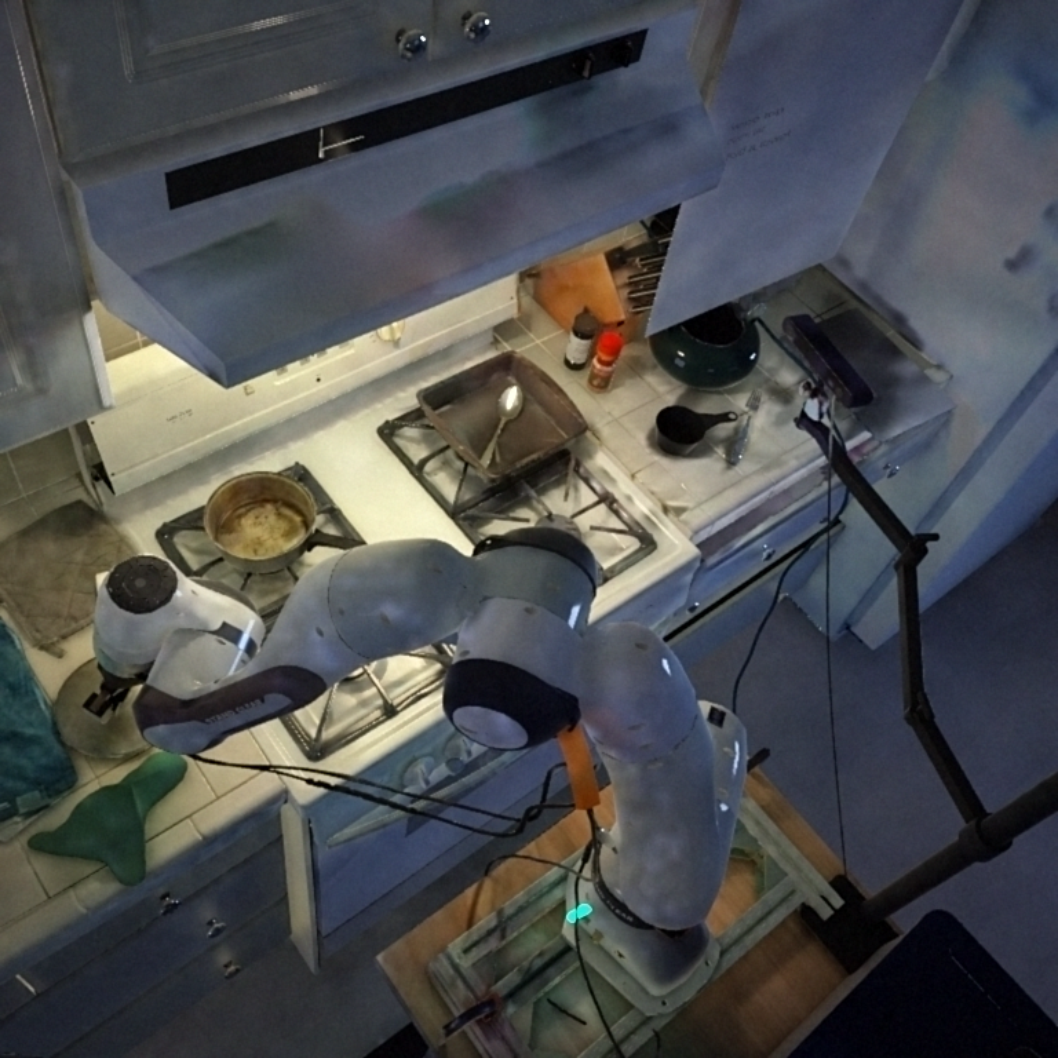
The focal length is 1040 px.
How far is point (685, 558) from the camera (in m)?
1.712
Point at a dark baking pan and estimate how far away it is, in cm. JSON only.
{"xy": [473, 393], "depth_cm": 182.6}
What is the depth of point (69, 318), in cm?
100.7
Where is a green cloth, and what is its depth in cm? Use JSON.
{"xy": [104, 823], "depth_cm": 126.4}
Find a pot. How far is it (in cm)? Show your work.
Position in the image: (261, 546)
Edges: (267, 471), (293, 562)
Apparent span = √((293 − 267)² + (562 − 471)²) = 95 px
True span ≈ 15.1 cm
Distance from the camera = focal length × true span ÷ apparent span = 1040 × 15.1 ÷ 95 = 165.3 cm
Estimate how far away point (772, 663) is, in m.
2.711
